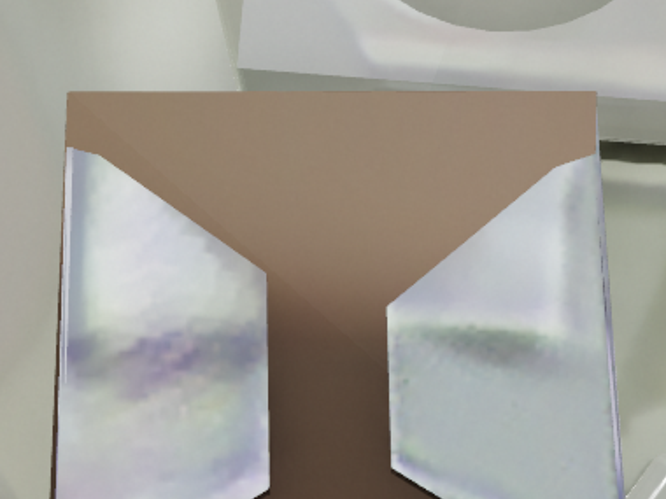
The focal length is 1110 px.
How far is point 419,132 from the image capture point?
15.2 cm

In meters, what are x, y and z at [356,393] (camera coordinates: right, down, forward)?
(0.003, 0.019, 0.149)

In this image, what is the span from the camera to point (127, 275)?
148 millimetres

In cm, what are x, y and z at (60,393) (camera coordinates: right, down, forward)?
(-3.6, 1.9, 14.6)

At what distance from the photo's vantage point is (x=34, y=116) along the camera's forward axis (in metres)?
0.224

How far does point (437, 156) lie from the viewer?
152mm

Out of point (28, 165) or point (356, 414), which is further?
point (28, 165)

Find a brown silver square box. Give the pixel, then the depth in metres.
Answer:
(363, 352), 0.149 metres

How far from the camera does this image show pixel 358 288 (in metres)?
0.150

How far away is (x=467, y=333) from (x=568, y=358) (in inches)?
0.54

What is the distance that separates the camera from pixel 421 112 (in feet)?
0.499

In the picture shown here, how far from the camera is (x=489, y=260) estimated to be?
15.0cm

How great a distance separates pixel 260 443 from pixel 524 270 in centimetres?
4.2

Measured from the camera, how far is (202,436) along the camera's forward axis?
146 mm

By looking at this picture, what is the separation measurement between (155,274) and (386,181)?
0.110 feet

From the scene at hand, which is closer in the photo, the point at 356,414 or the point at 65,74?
the point at 356,414
